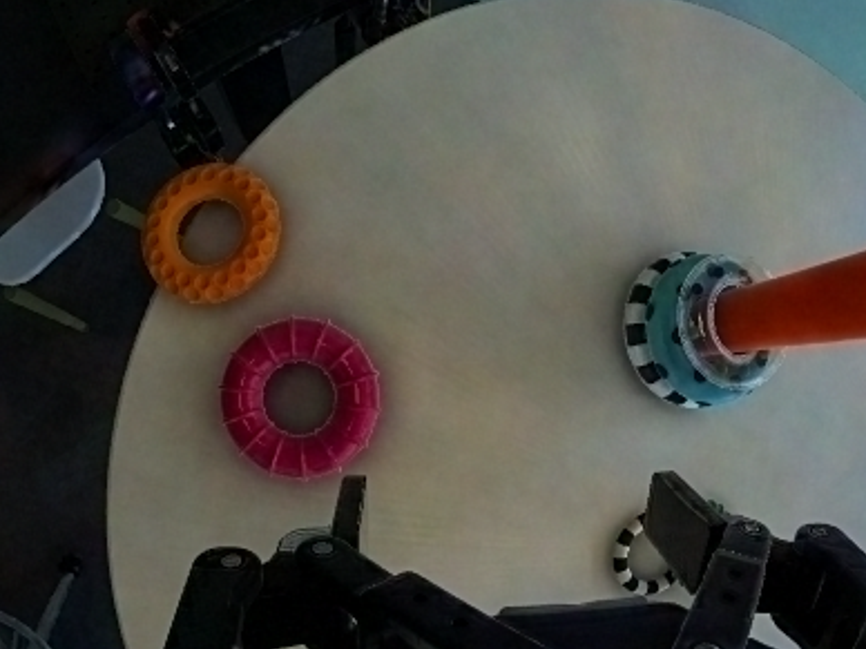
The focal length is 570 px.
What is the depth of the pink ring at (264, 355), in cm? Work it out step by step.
Physical size ≈ 9.3 cm
Edges: (295, 317), (305, 481)
Size in pixels = √((305 − 295)² + (481 − 317)²) = 164 px
Distance from the camera = focal length × physical size / size in pixels = 570 × 9.3 / 164 = 32.3 cm
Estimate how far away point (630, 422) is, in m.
0.360
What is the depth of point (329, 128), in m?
0.341
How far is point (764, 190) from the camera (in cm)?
38.0
